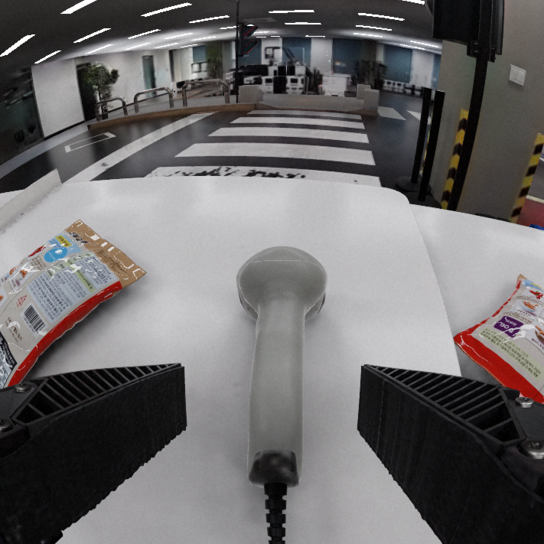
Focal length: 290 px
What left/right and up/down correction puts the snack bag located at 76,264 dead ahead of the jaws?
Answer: 20.4 cm left, 6.7 cm up
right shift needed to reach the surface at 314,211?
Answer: yes
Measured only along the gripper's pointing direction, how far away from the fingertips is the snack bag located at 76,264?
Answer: approx. 12.7 cm
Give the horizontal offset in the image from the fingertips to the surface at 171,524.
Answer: 6.4 cm left
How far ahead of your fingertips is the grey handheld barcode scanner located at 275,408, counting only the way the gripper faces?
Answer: approx. 2.8 cm
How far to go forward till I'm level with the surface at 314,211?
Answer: approx. 28.1 cm
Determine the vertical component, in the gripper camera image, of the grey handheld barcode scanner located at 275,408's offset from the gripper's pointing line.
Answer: 1.7 cm down
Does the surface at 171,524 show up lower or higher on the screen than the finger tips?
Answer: lower
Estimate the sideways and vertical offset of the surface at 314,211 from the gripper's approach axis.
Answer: 4.0 cm right, 15.8 cm up
